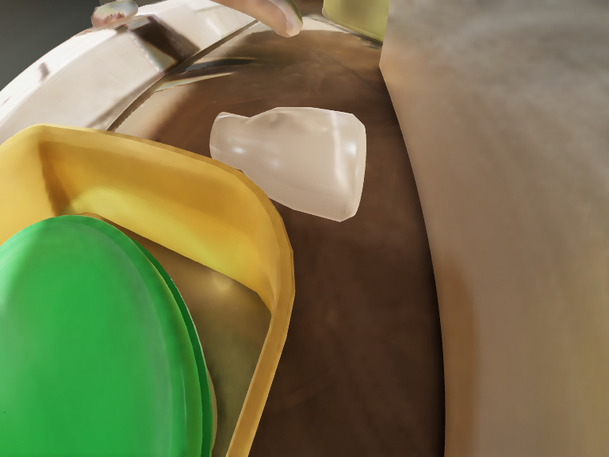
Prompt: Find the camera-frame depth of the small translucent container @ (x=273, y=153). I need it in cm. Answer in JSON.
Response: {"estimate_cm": 11.3}

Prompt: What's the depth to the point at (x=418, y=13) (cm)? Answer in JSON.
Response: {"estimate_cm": 14.9}

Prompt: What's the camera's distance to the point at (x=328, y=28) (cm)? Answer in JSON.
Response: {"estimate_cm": 41.2}

